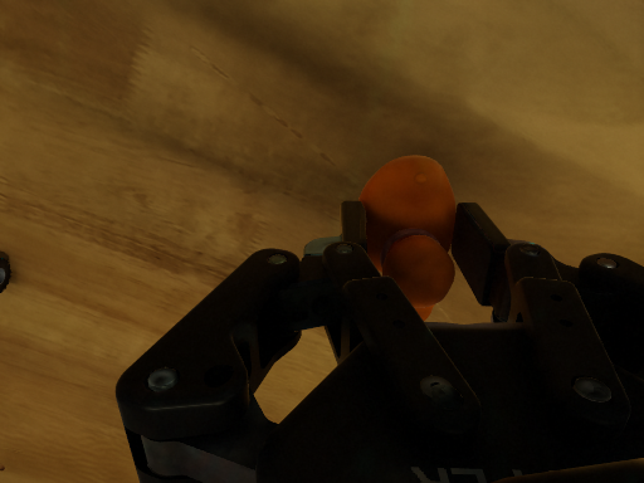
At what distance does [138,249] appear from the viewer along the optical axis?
9.66 inches

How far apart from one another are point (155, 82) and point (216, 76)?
0.094ft

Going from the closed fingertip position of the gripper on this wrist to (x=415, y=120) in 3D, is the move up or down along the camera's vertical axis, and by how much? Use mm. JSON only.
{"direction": "up", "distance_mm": 51}

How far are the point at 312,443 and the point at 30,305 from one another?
0.259 m

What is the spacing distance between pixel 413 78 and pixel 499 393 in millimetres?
158

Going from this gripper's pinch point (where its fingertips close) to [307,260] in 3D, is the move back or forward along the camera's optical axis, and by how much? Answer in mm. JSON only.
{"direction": "back", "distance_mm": 41}

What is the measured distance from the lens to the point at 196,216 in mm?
236

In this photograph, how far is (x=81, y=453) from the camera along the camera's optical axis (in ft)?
1.076

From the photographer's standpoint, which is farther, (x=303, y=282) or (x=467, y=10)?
(x=467, y=10)

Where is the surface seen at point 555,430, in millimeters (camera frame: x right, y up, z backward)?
(38, -31, -73)

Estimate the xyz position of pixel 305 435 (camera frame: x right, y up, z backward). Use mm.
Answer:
(-3, -31, -72)

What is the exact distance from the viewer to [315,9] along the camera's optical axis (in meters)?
0.189

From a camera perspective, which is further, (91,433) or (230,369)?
(91,433)

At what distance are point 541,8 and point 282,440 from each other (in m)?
0.201

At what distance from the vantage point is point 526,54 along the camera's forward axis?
0.643ft

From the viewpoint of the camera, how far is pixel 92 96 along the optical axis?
207 mm

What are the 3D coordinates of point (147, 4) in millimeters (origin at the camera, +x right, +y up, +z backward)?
(-74, 101, -189)

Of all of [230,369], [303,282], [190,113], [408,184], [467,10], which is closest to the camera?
[230,369]

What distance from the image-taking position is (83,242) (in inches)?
9.59

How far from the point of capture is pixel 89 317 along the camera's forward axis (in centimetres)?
26.8

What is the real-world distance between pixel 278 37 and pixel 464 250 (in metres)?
0.122

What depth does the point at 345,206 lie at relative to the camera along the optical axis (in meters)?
0.157

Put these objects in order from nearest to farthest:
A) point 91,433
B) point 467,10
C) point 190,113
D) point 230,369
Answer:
1. point 230,369
2. point 467,10
3. point 190,113
4. point 91,433

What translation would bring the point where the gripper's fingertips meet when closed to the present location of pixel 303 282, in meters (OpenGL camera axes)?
(-0.037, -0.018, 0.052)

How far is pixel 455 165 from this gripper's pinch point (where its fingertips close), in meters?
0.068

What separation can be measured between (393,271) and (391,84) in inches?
4.05

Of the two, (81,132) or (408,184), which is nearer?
(408,184)
